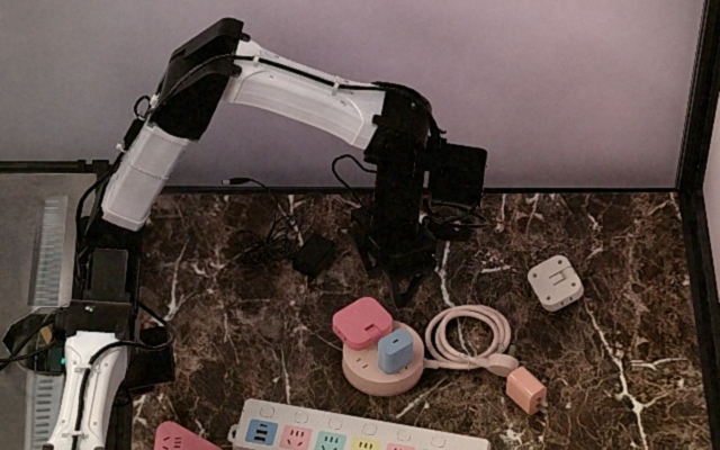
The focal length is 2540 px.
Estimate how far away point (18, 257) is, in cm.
324.5
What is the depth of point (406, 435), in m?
3.033
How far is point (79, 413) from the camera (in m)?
2.573
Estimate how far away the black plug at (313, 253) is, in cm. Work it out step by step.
Real size: about 5.6 cm
Opposite edges: (298, 272), (326, 238)
Size in the image = sqrt((326 - 298)^2 + (272 - 238)^2) = 44 px
Depth = focal length * real size / size in the image = 2540 * 5.6 / 44 = 323.3 cm
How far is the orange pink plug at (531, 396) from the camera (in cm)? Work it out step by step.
Real size: about 6.5 cm
Opposite edges: (509, 374), (547, 412)
Size in the image = sqrt((547 - 509)^2 + (412 - 374)^2) = 54 px
Depth = focal length * real size / size in the image = 2540 * 6.5 / 54 = 305.7 cm
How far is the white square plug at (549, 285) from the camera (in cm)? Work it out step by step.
Real size: about 5.8 cm
Opposite edges: (535, 294), (575, 272)
Size in the image = sqrt((575 - 535)^2 + (294 - 272)^2) = 46 px
Depth = focal length * real size / size in the image = 2540 * 5.8 / 46 = 320.3 cm
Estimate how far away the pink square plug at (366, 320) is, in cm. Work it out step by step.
Real size: about 6.7 cm
Opposite edges: (339, 337), (385, 309)
Size in the image = sqrt((385 - 339)^2 + (337 - 309)^2) = 54 px
Depth = focal length * real size / size in the image = 2540 * 6.7 / 54 = 315.1 cm
